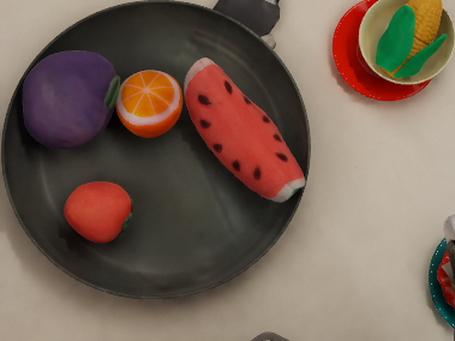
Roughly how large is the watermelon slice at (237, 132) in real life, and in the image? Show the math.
Real span ≈ 12.9 cm
Edge pixels: (184, 79), (296, 191)
Span in the image = √((296 − 184)² + (191 − 79)²) = 158 px
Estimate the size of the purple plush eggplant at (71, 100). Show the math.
Real span ≈ 7.9 cm
Edge pixels: (71, 50), (71, 148)
Span in the image = 148 − 50 = 98 px
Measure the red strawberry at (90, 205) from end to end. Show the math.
Real span ≈ 5.1 cm
Edge pixels: (69, 195), (128, 225)
Span in the image = √((128 − 69)² + (225 − 195)²) = 66 px
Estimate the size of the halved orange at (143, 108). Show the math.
Real span ≈ 5.7 cm
Edge pixels: (126, 126), (174, 78)
Span in the image = √((174 − 126)² + (126 − 78)²) = 68 px
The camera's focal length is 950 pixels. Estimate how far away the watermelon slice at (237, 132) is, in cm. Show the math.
Distance = focal length × real span / span in the image = 950 × 12.9 / 158 = 77.6 cm
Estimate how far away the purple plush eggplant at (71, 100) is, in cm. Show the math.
Distance = focal length × real span / span in the image = 950 × 7.9 / 98 = 76.6 cm
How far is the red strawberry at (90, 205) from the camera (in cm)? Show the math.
Distance = focal length × real span / span in the image = 950 × 5.1 / 66 = 73.4 cm
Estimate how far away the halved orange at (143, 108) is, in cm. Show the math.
Distance = focal length × real span / span in the image = 950 × 5.7 / 68 = 79.6 cm
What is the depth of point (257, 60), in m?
0.812
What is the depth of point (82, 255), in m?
0.771
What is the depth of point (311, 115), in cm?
82.4
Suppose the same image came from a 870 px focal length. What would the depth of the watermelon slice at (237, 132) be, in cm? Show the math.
Distance = focal length × real span / span in the image = 870 × 12.9 / 158 = 71.0 cm
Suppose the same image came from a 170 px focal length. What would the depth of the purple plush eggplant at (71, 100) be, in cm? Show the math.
Distance = focal length × real span / span in the image = 170 × 7.9 / 98 = 13.7 cm
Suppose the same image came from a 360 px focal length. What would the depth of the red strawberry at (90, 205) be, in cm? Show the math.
Distance = focal length × real span / span in the image = 360 × 5.1 / 66 = 27.8 cm
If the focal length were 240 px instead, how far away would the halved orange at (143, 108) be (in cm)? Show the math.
Distance = focal length × real span / span in the image = 240 × 5.7 / 68 = 20.1 cm
